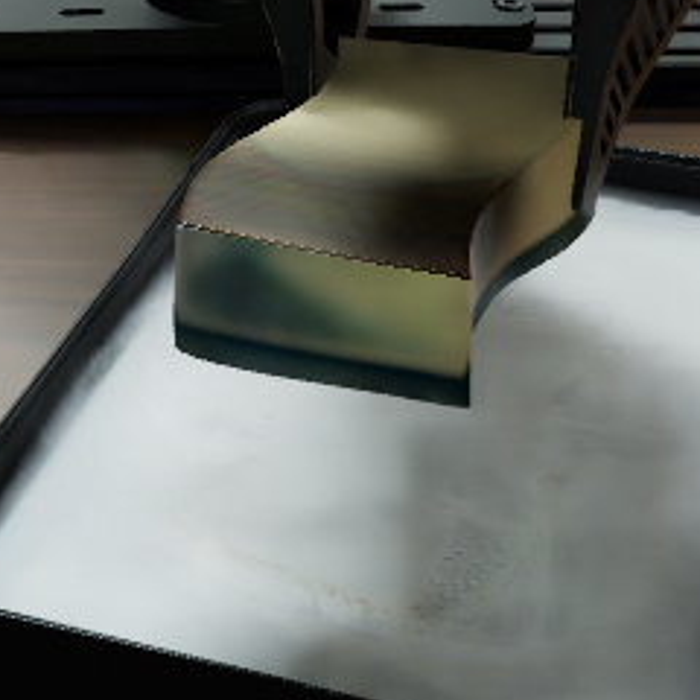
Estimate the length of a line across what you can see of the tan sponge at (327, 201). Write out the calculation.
Real size ≈ 9.0 cm
Edges: (192, 179), (571, 243)
Apparent size = √((571 − 192)² + (243 − 179)²) = 384 px
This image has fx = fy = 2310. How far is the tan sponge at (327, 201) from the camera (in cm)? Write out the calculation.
Depth = focal length × real size ÷ apparent size = 2310 × 9.0 ÷ 384 = 54.1 cm
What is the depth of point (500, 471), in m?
0.567
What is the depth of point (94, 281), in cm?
70.5
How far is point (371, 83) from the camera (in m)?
0.546
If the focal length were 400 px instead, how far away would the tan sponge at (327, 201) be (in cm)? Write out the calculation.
Depth = focal length × real size ÷ apparent size = 400 × 9.0 ÷ 384 = 9.4 cm
